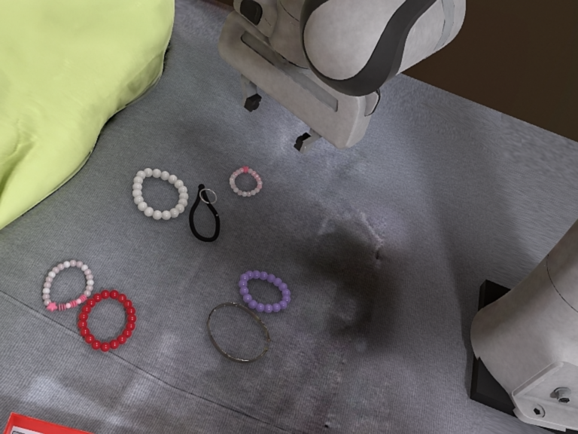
Figure out whether the pink bead bracelet seen at <244, 194> or the metal bangle seen at <218, 348> is nearer the camera.
Answer: metal bangle
What's the camera's distance to point <546, 359>, in cm? Digits only.
Answer: 73.1
How much is the distance from the pink bead bracelet seen at <244, 194> to the purple bead bracelet seen at <242, 290>, in cm? Digits only.
Answer: 15.3
